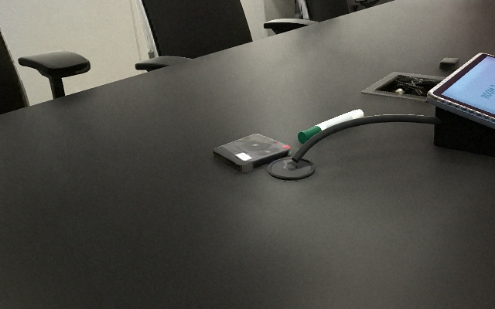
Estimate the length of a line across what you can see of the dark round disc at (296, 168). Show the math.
Real span: about 6.0 cm
Edge pixels: (267, 168), (315, 168)
Span in the image = 315 - 267 = 48 px
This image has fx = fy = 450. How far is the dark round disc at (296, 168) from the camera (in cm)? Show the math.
Depth = focal length * real span / span in the image = 450 * 6.0 / 48 = 56.2 cm
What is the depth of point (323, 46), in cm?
125.8
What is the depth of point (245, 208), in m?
0.499
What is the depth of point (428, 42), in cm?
121.7
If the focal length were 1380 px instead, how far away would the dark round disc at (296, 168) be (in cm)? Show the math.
Depth = focal length * real span / span in the image = 1380 * 6.0 / 48 = 172.5 cm
